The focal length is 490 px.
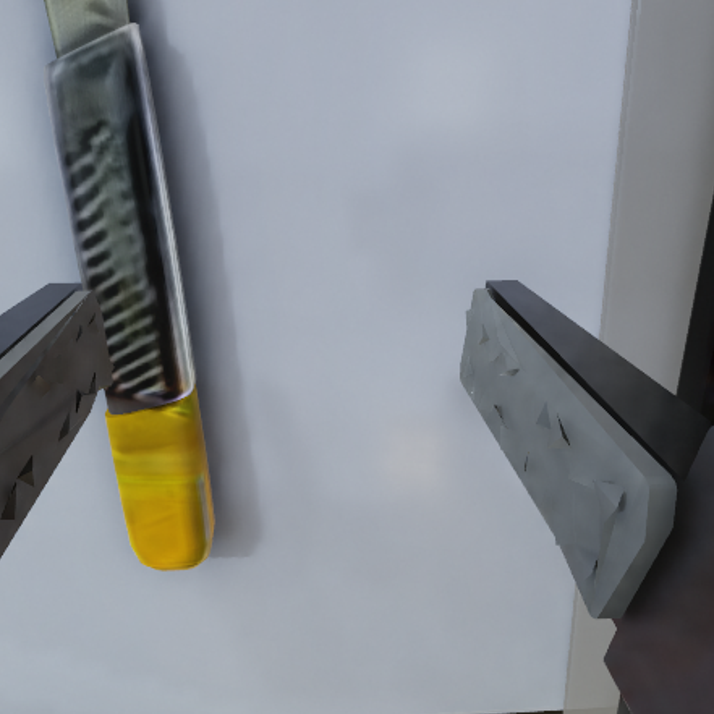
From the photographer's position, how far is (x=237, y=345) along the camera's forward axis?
0.148 m

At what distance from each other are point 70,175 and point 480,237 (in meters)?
0.107

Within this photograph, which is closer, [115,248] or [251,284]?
[115,248]

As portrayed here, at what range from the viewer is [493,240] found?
14.2 centimetres

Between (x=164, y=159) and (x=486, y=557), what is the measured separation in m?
0.183

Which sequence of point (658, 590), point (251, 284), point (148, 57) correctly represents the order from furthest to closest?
point (251, 284)
point (148, 57)
point (658, 590)

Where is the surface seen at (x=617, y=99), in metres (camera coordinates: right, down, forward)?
(0.064, -0.065, 0.129)

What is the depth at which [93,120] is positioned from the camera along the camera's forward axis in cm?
10.5

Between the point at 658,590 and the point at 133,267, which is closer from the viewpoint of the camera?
the point at 658,590

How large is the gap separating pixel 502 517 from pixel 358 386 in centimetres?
8.1

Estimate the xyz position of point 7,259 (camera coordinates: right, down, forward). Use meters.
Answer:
(-0.099, -0.027, 0.128)

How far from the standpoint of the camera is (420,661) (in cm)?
23.1

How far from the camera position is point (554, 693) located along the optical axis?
0.252m

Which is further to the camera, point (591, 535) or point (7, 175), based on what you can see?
point (7, 175)

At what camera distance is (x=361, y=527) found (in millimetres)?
189

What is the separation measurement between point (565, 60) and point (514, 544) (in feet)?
0.541

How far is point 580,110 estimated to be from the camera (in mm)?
129

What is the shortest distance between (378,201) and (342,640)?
0.188 meters

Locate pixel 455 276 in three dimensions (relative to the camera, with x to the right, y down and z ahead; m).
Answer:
(0.027, -0.024, 0.146)

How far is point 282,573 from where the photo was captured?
0.645ft

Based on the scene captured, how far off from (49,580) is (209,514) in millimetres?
83

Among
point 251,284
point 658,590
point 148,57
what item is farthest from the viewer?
point 251,284

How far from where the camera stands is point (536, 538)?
7.88 inches
